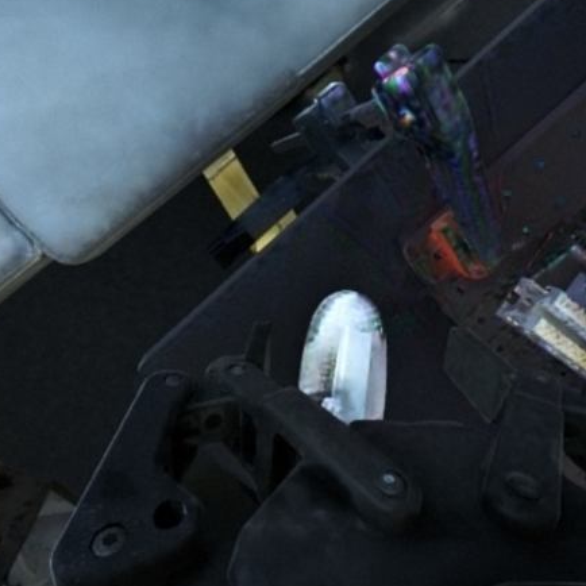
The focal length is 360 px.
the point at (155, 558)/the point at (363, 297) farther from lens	The point at (363, 297).
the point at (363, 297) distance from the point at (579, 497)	105 millimeters.
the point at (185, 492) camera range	69 millimeters.
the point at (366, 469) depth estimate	72 millimeters.
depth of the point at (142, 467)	73 millimeters.
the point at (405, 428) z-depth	92 millimeters.
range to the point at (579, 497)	75 millimeters.
